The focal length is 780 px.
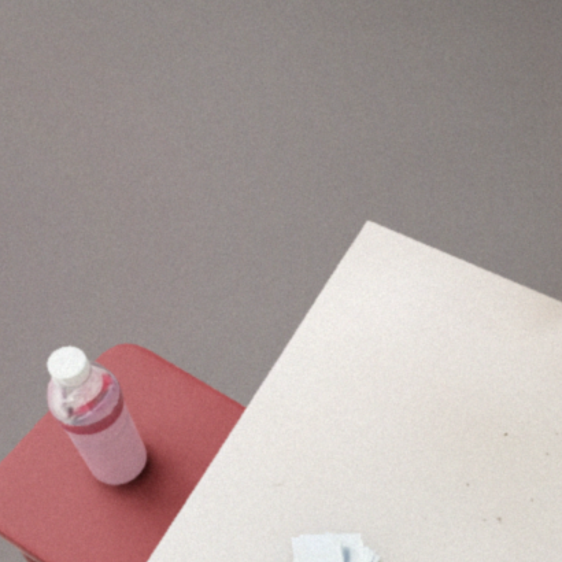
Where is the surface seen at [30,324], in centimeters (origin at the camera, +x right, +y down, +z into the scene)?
(-47.4, 8.9, 157.8)

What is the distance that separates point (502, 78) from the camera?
1961mm

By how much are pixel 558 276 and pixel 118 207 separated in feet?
3.091

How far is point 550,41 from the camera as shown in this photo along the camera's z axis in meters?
2.039

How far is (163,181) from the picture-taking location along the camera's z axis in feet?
5.855

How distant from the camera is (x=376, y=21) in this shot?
6.854 ft

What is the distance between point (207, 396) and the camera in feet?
3.196

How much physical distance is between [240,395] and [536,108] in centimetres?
103.0

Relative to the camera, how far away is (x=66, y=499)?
0.903 meters

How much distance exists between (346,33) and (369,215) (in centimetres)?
59.1

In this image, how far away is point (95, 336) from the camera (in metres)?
1.557

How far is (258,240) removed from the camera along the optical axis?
1.684 metres

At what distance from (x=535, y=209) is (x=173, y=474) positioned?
1.127 metres

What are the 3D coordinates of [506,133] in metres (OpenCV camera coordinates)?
(0.536, -0.345, 1.852)

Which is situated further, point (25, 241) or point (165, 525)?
point (25, 241)

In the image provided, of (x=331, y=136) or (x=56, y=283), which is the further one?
(x=331, y=136)
